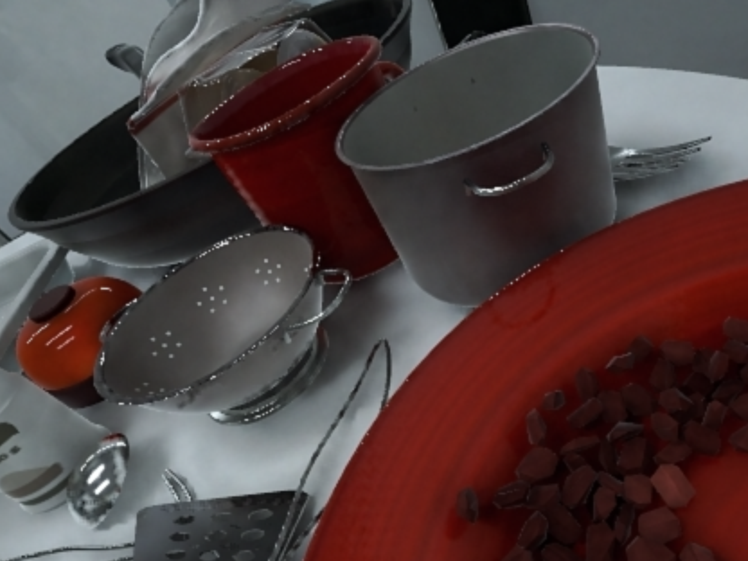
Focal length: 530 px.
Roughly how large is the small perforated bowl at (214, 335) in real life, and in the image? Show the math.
Actual size: about 7.4 cm
Opposite edges: (140, 406), (319, 267)
Apparent size = sqrt((319 - 140)^2 + (406 - 267)^2) = 227 px
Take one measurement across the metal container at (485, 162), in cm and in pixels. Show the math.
Actual size: about 8.2 cm
Opposite edges: (382, 224), (600, 94)
Apparent size = sqrt((600 - 382)^2 + (224 - 94)^2) = 254 px
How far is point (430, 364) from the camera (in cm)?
16.2
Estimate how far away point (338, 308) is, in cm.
24.6
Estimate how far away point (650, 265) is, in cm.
16.6
